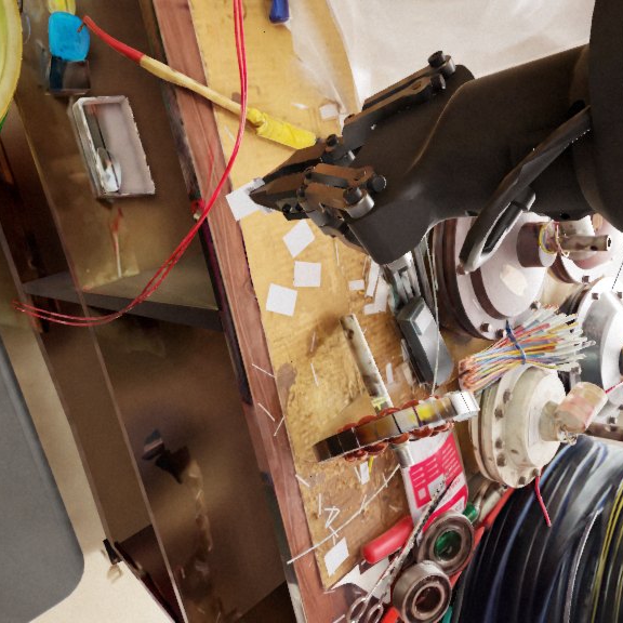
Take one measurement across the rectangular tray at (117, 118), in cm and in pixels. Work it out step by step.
Real span ≈ 13.0 cm
Edges: (98, 96), (127, 196)
Span in the image = √((127 − 98)² + (196 − 96)²) = 104 px
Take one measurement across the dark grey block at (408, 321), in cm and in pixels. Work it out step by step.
Real span ≈ 3.6 cm
Edges: (394, 327), (431, 314)
Span in the image = √((431 − 394)² + (327 − 314)²) = 39 px
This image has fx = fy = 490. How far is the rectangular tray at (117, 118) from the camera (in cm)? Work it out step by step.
Depth = focal length × real span ÷ span in the image = 490 × 13.0 ÷ 104 = 61.2 cm
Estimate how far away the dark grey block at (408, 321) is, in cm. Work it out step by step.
Depth = focal length × real span ÷ span in the image = 490 × 3.6 ÷ 39 = 45.2 cm
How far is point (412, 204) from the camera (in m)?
0.178
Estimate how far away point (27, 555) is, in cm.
82.2
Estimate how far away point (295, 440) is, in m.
0.417
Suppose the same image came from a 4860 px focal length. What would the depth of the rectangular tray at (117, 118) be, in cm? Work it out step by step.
Depth = focal length × real span ÷ span in the image = 4860 × 13.0 ÷ 104 = 607.5 cm
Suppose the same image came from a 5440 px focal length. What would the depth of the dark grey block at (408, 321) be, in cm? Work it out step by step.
Depth = focal length × real span ÷ span in the image = 5440 × 3.6 ÷ 39 = 502.2 cm
